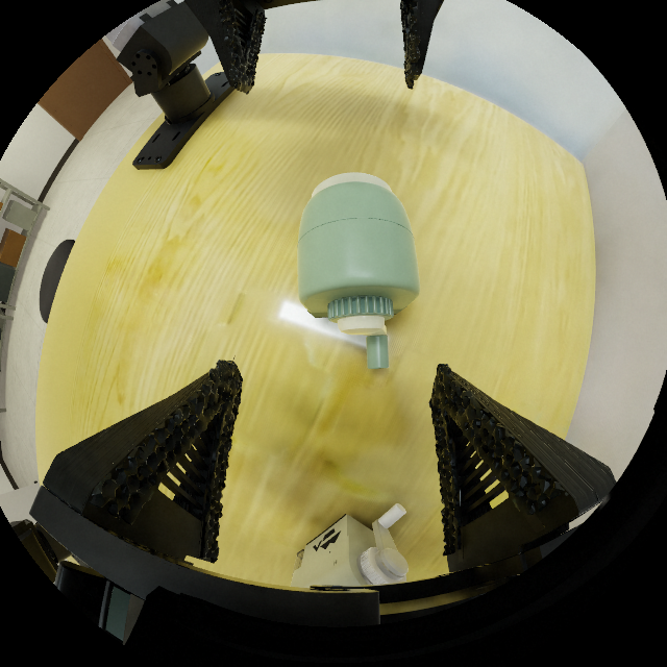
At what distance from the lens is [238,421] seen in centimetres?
17.4

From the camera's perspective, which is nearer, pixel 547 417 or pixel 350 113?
pixel 547 417

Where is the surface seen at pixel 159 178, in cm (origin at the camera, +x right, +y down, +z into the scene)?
(-19.0, -16.9, 20.2)

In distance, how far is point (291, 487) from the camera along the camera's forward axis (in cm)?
16.7

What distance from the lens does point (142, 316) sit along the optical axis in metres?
0.186

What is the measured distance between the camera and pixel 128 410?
17.8 centimetres

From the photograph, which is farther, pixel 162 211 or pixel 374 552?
pixel 162 211

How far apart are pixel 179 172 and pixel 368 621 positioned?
1.055 feet

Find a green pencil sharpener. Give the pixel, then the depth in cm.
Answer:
[354, 227], 10.2 cm

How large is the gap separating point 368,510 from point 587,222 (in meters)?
0.380

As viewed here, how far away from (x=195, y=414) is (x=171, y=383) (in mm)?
145

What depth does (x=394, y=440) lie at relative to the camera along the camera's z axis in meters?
0.168

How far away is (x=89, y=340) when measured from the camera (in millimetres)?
187

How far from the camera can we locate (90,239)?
20.1 centimetres

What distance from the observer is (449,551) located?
0.210 ft

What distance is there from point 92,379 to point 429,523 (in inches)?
13.57

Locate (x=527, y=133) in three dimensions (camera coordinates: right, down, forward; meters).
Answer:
(0.251, -0.258, 0.194)
